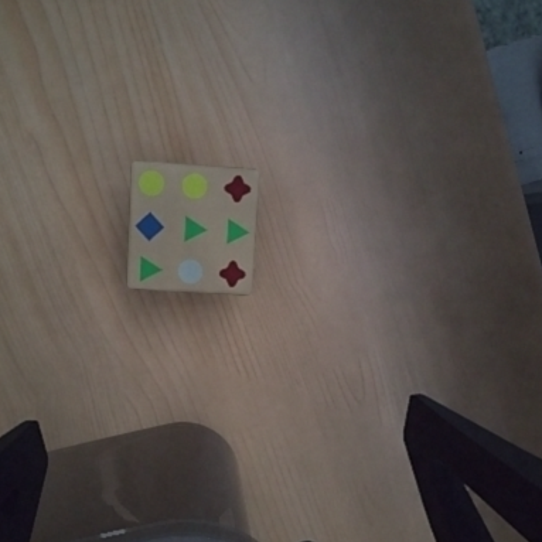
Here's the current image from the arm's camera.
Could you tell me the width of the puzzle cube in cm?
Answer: roughly 5.6 cm
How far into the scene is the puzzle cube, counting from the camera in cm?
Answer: roughly 19.7 cm
